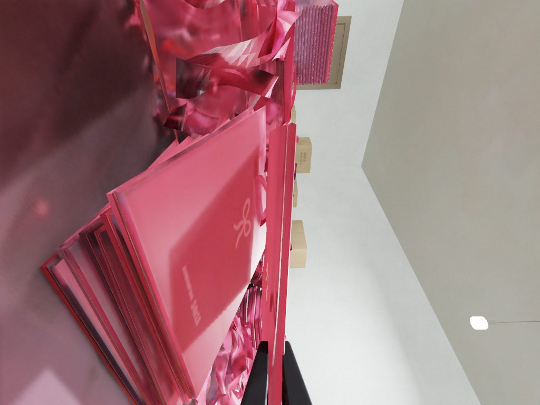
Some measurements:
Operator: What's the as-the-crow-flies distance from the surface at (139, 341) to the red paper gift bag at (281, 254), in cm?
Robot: About 8cm.
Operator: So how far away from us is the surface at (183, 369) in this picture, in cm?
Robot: About 13cm.
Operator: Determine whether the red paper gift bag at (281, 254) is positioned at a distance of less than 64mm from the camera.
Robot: No.
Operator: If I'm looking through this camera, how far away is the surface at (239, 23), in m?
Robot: About 0.21m.
